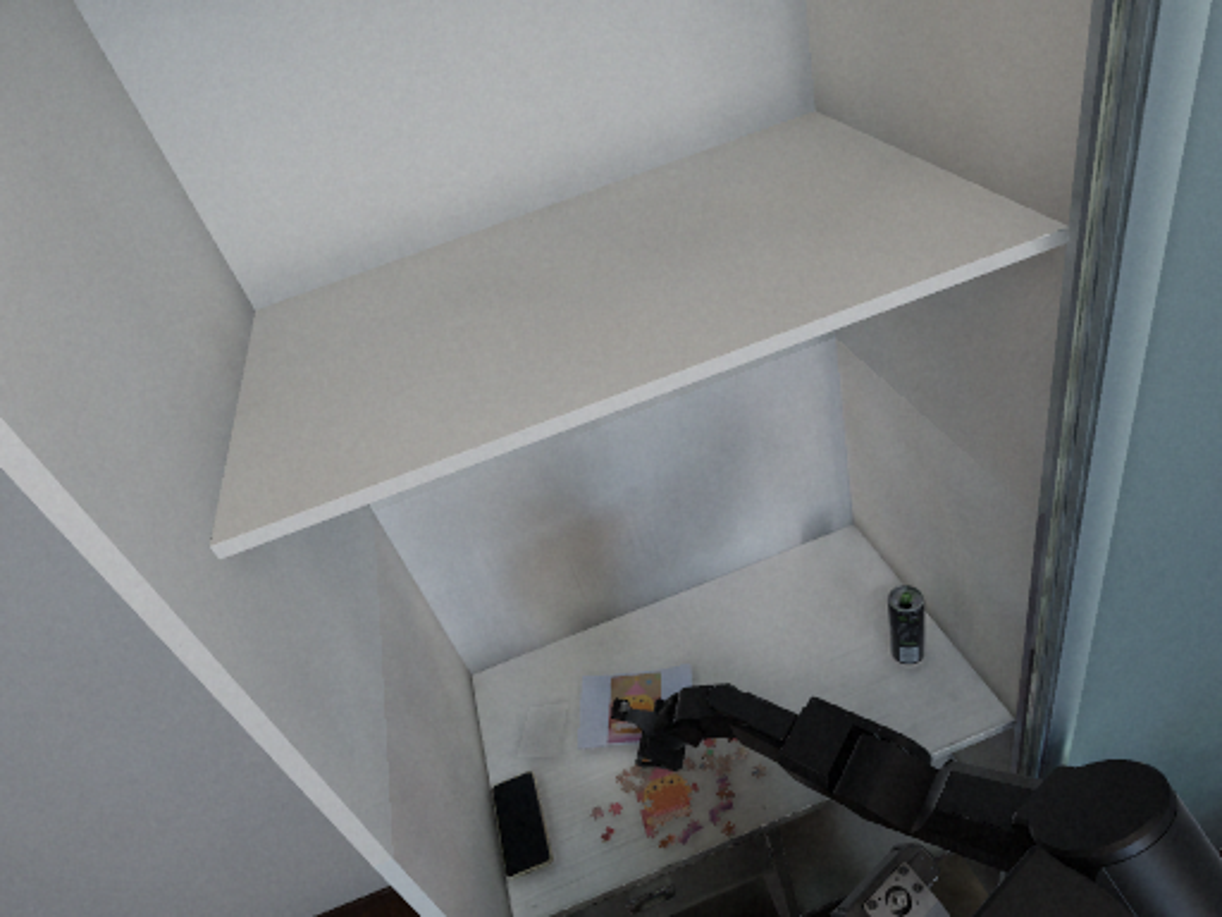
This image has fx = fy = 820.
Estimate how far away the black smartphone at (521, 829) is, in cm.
137.2
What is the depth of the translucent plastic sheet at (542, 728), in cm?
156.3
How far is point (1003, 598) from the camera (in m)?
1.174
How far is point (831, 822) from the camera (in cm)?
157.9
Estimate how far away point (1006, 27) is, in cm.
75.8
